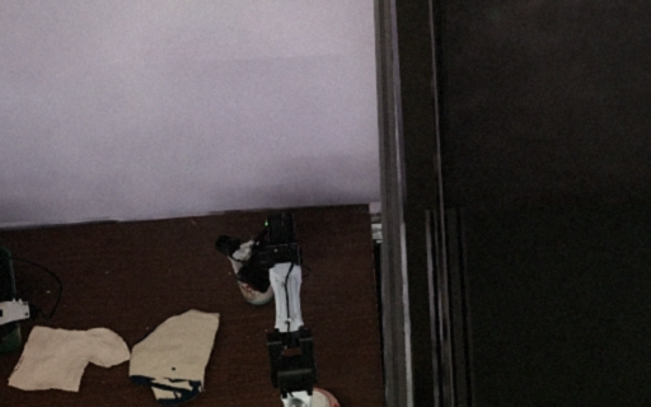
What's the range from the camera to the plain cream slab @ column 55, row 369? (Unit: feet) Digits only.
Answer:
14.5
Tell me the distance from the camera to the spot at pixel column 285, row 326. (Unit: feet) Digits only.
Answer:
13.1
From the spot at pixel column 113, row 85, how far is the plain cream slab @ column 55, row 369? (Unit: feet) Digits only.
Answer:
2.2
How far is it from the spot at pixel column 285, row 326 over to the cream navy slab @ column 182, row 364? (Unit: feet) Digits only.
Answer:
1.6
